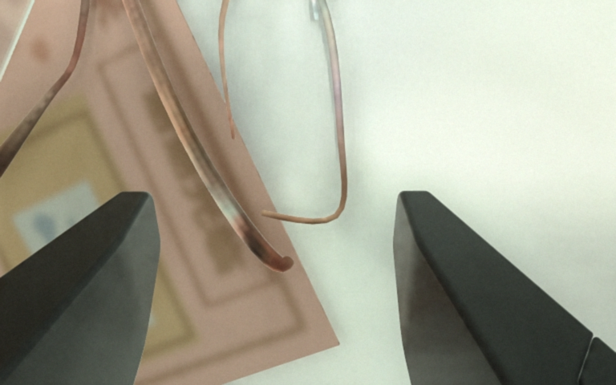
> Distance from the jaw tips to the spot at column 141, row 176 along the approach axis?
5 centimeters
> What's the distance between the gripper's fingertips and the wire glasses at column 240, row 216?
4 centimeters
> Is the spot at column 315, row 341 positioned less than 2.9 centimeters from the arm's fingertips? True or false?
False
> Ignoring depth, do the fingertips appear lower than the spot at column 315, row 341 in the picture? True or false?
False
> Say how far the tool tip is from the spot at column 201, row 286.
6 centimeters
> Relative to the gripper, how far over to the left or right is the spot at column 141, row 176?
3 centimeters to the left
